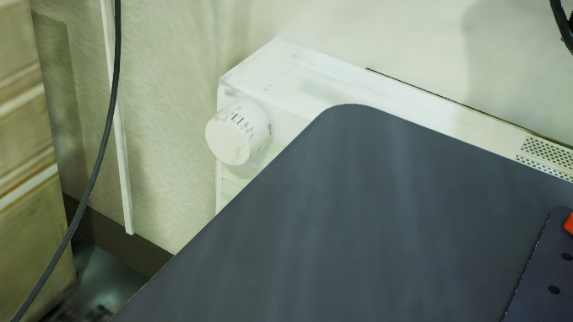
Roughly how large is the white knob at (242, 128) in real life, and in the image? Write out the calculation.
Actual size ≈ 7.1 cm
Edge pixels: (214, 154), (263, 109)
Apparent size = sqrt((263 - 214)^2 + (154 - 109)^2) = 67 px
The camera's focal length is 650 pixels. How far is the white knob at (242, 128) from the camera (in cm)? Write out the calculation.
Depth = focal length * actual size / apparent size = 650 * 7.1 / 67 = 68.9 cm
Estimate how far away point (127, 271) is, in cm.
127.6
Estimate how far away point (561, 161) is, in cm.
61.9
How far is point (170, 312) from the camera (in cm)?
30.5
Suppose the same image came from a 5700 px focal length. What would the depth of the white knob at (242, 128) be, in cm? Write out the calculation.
Depth = focal length * actual size / apparent size = 5700 * 7.1 / 67 = 604.0 cm
